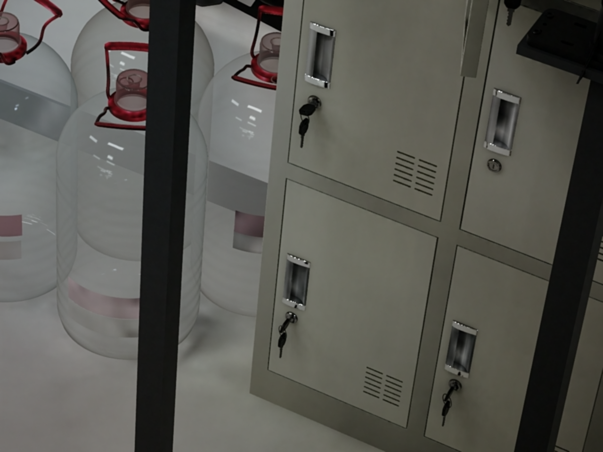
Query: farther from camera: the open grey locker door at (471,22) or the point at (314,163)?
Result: The point at (314,163).
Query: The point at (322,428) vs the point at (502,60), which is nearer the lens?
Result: The point at (502,60).
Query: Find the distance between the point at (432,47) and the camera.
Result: 2.86 m.
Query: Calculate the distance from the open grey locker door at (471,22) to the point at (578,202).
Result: 0.30 m.
